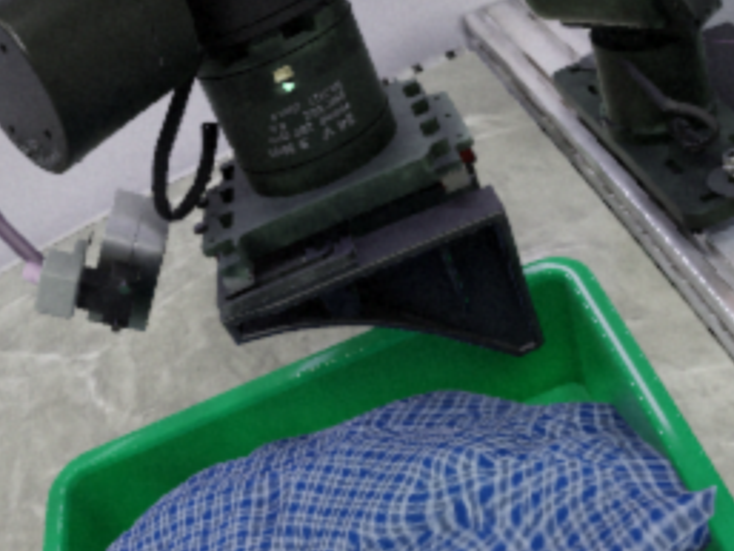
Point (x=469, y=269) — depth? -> 324 mm
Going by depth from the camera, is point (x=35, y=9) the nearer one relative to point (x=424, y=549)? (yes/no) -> yes
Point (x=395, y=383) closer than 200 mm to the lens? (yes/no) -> no
